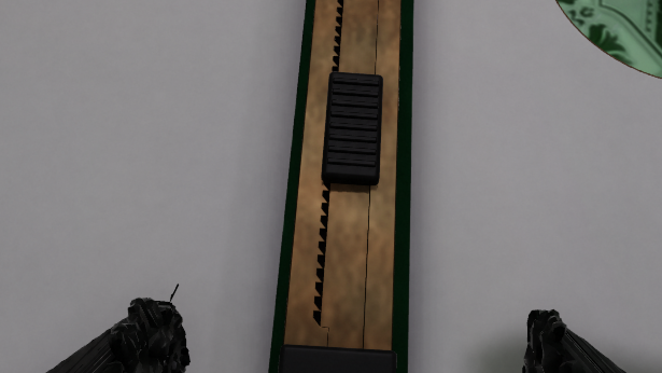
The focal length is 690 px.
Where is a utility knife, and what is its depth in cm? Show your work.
Pixel: (358, 87)
Opposite edges: (295, 109), (412, 116)
Span in pixels = √((412 − 295)² + (116 − 109)²) = 117 px
Physical span ≈ 2.8 cm
Depth = focal length × physical span / span in pixels = 690 × 2.8 / 117 = 16.5 cm
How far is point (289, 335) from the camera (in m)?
0.138
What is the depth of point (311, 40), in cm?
17.0
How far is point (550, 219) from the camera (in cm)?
16.6
